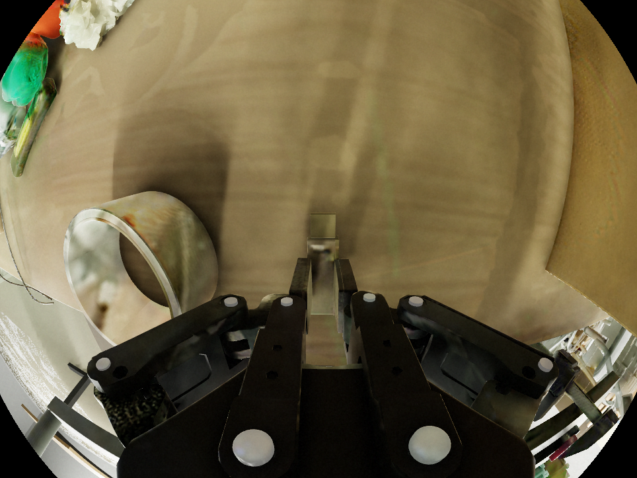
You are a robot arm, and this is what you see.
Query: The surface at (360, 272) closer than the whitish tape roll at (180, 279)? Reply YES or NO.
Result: NO.
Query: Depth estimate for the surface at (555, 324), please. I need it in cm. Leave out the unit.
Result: 16.9
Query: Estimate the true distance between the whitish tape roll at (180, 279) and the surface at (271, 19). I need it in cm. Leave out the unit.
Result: 14.3
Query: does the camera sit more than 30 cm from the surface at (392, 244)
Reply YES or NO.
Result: NO.
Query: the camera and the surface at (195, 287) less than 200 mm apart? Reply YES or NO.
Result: YES.
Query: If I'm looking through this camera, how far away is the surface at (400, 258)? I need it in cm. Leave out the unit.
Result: 13.8
